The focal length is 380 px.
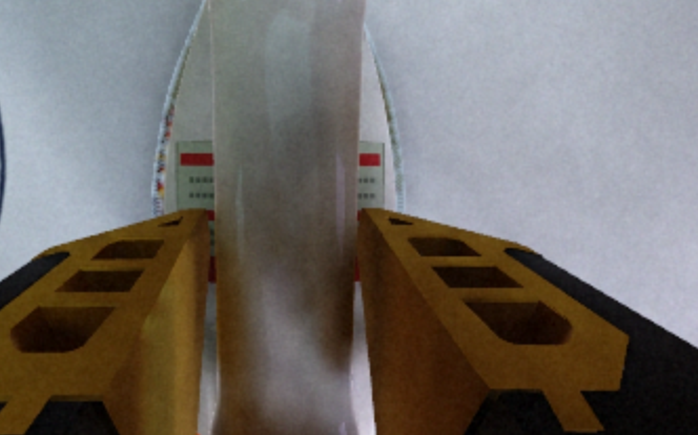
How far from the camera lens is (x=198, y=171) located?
0.120 metres

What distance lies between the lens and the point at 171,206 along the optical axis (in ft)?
0.404

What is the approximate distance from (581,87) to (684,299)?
0.118 meters

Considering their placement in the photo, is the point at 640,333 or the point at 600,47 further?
the point at 600,47

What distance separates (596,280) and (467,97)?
0.112 metres

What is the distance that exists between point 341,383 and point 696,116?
0.223 metres

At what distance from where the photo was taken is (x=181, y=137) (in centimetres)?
12.0

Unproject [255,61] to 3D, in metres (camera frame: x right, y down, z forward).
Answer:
(-0.018, -0.029, 0.066)

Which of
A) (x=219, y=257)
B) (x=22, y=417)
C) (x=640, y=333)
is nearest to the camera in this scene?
(x=22, y=417)

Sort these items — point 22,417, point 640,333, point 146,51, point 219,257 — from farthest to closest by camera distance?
1. point 146,51
2. point 219,257
3. point 640,333
4. point 22,417

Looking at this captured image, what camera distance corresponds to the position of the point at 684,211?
220 millimetres

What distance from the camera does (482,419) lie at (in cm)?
4.5

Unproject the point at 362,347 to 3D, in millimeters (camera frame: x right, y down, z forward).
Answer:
(2, 42, 136)

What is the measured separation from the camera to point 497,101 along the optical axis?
19.8 cm

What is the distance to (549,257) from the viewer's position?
0.215 m

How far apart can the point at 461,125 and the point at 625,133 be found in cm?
7.9

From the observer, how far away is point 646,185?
216mm

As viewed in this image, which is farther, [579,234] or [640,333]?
[579,234]

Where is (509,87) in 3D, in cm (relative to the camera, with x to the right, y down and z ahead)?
(7.5, -6.5, 19.8)

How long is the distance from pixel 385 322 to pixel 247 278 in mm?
28

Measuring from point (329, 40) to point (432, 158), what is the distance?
0.132 m

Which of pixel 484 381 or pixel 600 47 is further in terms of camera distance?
pixel 600 47

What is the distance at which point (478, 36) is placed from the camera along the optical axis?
0.190 meters
